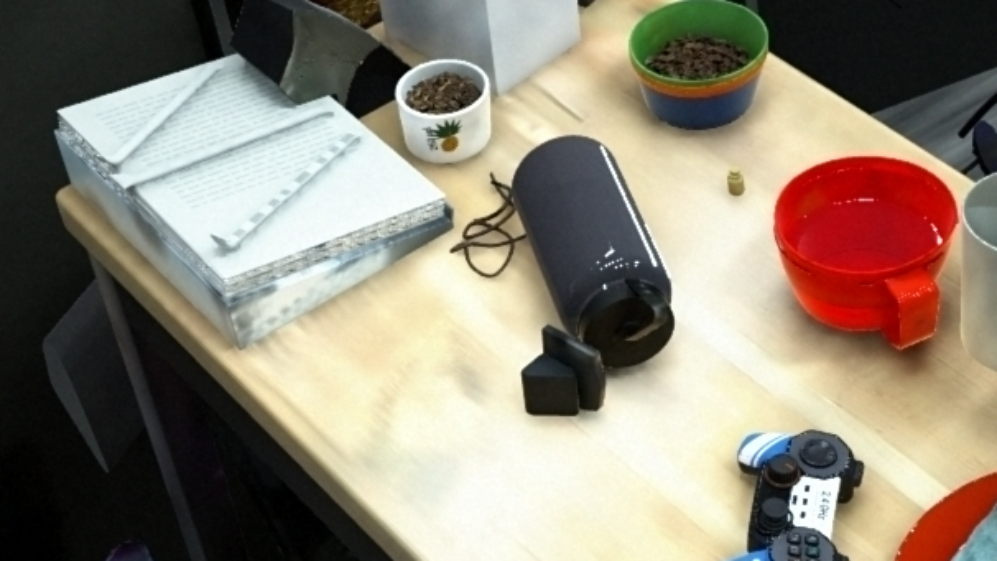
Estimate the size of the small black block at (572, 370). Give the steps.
Physical size ≈ 6.4 cm
Edges: (521, 370), (603, 370)
Size in pixels = 603 − 521 = 82 px
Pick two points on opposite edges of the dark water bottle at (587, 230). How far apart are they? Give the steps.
Physical size ≈ 8.9 cm
Edges: (533, 252), (638, 210)
Size in pixels = √((638 − 533)² + (252 − 210)²) = 113 px
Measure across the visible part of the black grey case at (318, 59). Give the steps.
Physical size ≈ 15.6 cm
Edges: (240, 16), (391, 100)
Size in pixels = √((391 − 240)² + (100 − 16)²) = 173 px
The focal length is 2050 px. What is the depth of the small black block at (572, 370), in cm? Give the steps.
Depth = focal length × physical size / size in pixels = 2050 × 6.4 / 82 = 160.0 cm
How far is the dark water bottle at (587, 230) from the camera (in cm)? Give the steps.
Depth = focal length × physical size / size in pixels = 2050 × 8.9 / 113 = 161.5 cm
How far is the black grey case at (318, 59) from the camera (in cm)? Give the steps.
Depth = focal length × physical size / size in pixels = 2050 × 15.6 / 173 = 184.9 cm
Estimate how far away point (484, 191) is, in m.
1.770
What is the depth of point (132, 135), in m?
1.757
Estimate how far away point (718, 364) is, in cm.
159.8
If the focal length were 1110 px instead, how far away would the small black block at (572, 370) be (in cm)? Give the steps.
Depth = focal length × physical size / size in pixels = 1110 × 6.4 / 82 = 86.6 cm
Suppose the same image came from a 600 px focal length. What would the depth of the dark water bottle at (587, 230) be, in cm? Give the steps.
Depth = focal length × physical size / size in pixels = 600 × 8.9 / 113 = 47.3 cm
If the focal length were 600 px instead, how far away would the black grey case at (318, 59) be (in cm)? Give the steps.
Depth = focal length × physical size / size in pixels = 600 × 15.6 / 173 = 54.1 cm
